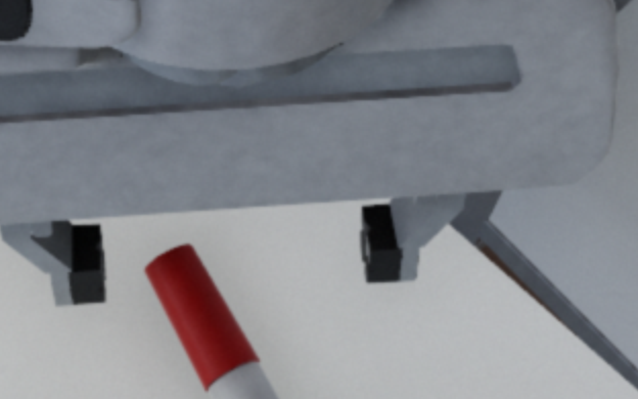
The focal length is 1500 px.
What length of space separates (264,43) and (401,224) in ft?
0.403

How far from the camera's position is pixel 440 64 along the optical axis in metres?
0.371

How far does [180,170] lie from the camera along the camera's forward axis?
0.384m

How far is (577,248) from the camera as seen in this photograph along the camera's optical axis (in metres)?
0.934

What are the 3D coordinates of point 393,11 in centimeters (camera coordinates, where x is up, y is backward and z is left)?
(4.4, -35.2, -1.7)

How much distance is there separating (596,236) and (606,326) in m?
0.105

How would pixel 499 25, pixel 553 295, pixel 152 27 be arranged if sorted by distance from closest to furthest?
pixel 152 27 < pixel 499 25 < pixel 553 295

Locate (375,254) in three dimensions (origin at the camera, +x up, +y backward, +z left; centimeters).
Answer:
(-1.6, -43.1, -1.6)

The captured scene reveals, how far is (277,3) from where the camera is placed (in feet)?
1.031

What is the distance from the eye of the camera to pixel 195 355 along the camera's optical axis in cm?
45.0

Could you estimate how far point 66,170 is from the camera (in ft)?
1.243

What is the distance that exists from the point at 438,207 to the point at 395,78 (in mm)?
57

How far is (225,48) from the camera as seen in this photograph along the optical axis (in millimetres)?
321

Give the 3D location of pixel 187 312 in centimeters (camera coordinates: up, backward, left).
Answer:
(-3.4, -45.2, 4.0)

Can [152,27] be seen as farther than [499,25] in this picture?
No

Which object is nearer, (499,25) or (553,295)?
(499,25)

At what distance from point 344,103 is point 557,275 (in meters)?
0.639

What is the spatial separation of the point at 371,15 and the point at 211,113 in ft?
0.183

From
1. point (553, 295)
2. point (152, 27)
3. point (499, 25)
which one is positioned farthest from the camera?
point (553, 295)

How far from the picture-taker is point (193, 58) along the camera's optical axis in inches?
12.72

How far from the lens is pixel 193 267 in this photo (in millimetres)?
457

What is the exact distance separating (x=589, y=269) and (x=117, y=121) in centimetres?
61.5
